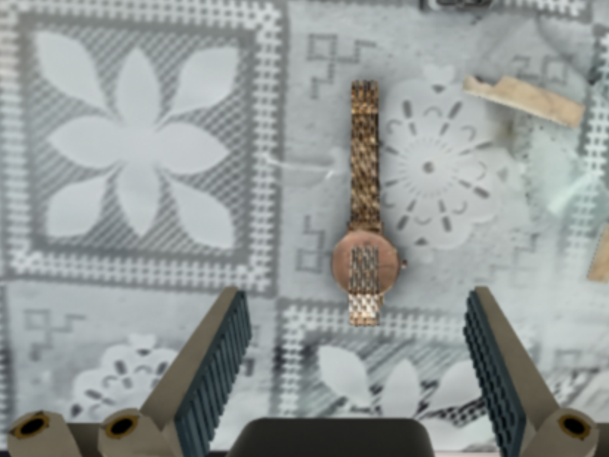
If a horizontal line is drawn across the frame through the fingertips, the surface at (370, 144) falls above it.
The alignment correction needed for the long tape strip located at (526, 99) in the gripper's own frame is 76 mm right and 59 mm up.
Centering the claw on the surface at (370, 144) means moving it 5 mm right and 41 mm up.
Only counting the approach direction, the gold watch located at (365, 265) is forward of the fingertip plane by 28 mm.
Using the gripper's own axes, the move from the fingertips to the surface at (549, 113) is 87 mm right, 53 mm up and 69 mm forward.
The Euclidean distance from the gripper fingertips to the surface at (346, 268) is 48 mm.
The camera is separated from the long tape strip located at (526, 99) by 200 mm.
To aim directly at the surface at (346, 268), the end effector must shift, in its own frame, down.
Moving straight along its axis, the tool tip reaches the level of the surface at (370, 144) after 61 mm.
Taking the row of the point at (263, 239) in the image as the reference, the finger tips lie below it.
